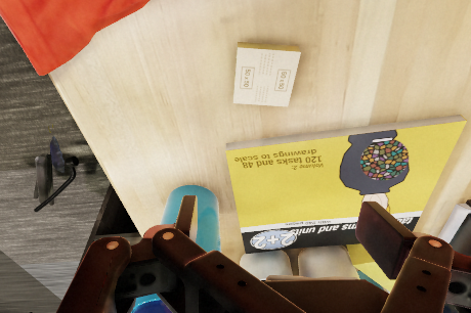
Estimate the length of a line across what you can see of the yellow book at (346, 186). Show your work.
Physical size ≈ 22.8 cm
Endpoints: (234, 200), (440, 175)
Apparent size = √((440 − 234)² + (200 − 175)²) = 208 px
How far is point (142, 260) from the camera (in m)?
0.103
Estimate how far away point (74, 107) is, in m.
0.283
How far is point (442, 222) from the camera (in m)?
0.397
